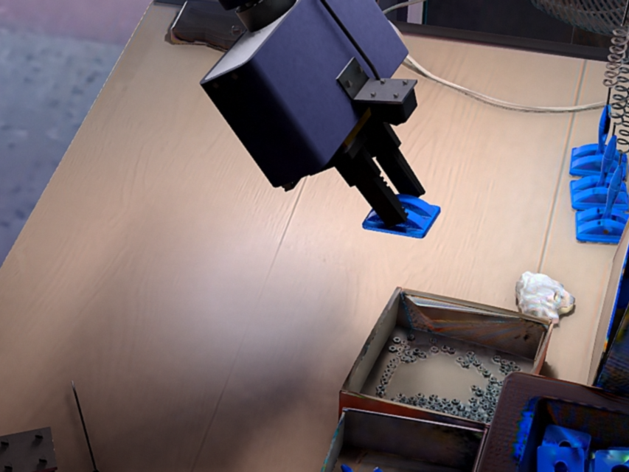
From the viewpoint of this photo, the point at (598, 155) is 1.5 m away.
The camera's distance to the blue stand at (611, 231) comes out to 1.4 m.
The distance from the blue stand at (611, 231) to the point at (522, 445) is 0.3 m.
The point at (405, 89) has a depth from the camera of 1.2 m.
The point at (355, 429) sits 1.3 m from the camera.
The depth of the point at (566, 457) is 1.2 m.
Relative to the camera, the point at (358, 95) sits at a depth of 1.2 m.
